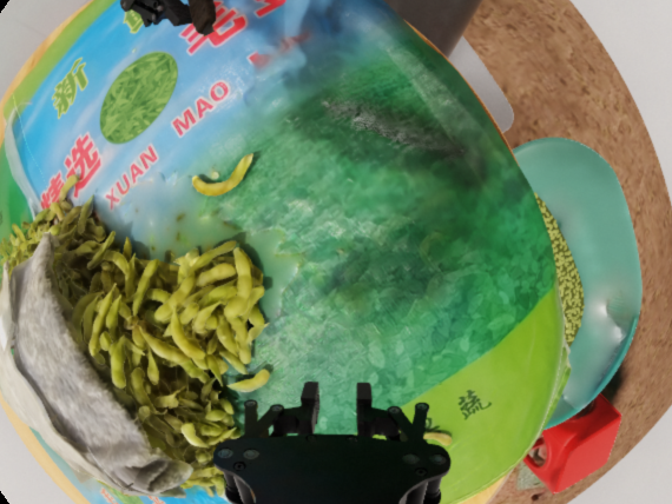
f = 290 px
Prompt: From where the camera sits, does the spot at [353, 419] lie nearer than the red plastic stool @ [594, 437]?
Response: yep

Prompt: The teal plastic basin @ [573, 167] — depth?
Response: 34 centimetres

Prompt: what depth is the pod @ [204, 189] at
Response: 22 centimetres

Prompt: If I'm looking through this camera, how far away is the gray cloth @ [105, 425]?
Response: 15 centimetres

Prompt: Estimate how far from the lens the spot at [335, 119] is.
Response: 22 centimetres

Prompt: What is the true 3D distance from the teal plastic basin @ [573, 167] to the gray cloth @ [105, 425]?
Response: 65 centimetres

